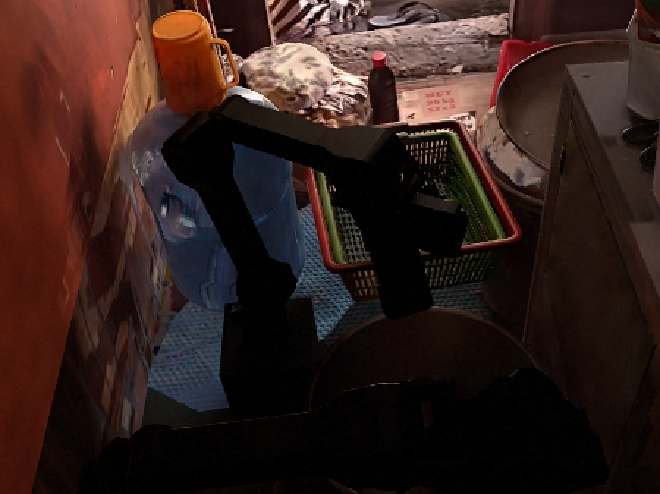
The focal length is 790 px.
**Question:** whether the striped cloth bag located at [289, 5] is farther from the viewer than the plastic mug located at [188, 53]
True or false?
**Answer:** True

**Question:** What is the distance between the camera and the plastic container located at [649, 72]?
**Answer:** 31.0 inches

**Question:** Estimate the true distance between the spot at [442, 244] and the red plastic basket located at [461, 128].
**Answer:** 18.1 inches

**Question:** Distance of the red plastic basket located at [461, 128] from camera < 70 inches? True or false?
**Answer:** True

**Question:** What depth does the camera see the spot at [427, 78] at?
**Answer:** 77.9 inches

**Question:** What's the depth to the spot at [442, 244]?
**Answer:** 33.6 inches

